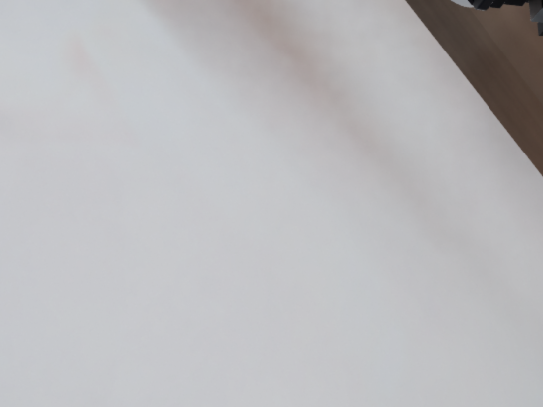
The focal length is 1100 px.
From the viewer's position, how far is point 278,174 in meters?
0.567

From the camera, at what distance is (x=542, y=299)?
68.4 cm

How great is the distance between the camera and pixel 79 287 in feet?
1.547

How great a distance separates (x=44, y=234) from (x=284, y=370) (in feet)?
0.454

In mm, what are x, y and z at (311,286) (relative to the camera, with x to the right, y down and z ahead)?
(20, 42, 559)

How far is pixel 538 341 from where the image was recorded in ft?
2.195

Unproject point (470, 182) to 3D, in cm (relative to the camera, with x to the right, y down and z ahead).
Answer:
(12.2, -1.3, 67.1)

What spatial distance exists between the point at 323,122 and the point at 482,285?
14.2cm

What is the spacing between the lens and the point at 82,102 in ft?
1.640

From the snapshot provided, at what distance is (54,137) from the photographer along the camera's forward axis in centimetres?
48.5

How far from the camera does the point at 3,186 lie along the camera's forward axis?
0.461 meters

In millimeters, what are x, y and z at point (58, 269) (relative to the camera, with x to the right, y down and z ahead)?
(-89, 28, 467)

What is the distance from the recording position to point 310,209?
57.5cm

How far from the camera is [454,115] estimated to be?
0.681m
